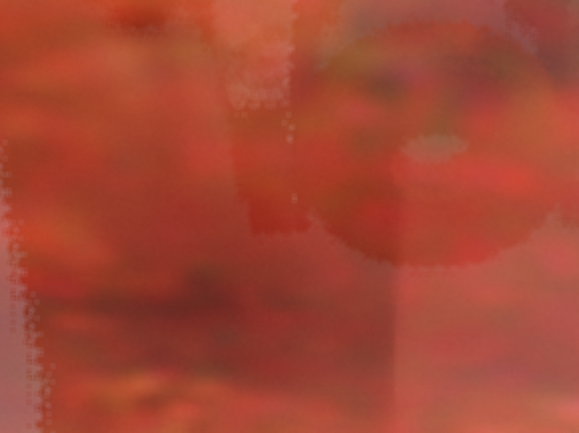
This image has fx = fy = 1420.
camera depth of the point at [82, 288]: 14 centimeters.
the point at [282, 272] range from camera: 13 centimeters.
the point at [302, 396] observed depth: 14 centimeters.
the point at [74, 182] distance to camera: 13 centimeters.
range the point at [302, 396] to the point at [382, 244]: 2 centimeters.
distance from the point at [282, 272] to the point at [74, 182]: 2 centimeters.
